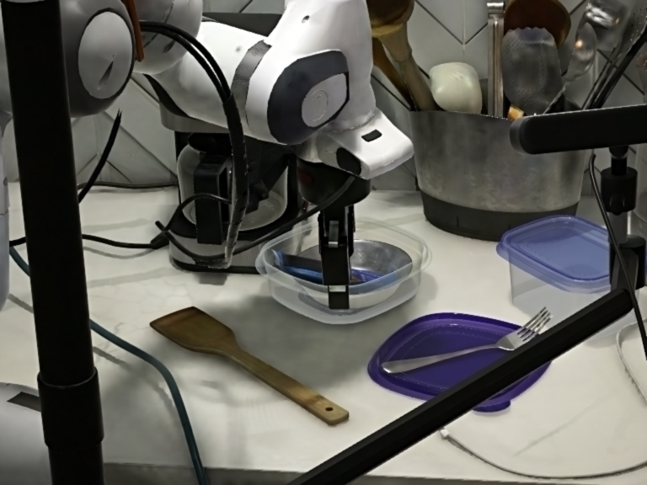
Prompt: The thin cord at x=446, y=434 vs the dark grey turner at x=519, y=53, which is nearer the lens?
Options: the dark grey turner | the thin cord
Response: the thin cord

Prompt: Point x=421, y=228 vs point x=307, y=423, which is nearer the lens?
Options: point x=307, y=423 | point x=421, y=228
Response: point x=307, y=423

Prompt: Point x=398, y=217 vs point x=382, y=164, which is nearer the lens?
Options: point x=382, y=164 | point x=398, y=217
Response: point x=382, y=164

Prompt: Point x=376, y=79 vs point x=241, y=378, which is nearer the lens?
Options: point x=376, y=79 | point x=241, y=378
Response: point x=241, y=378

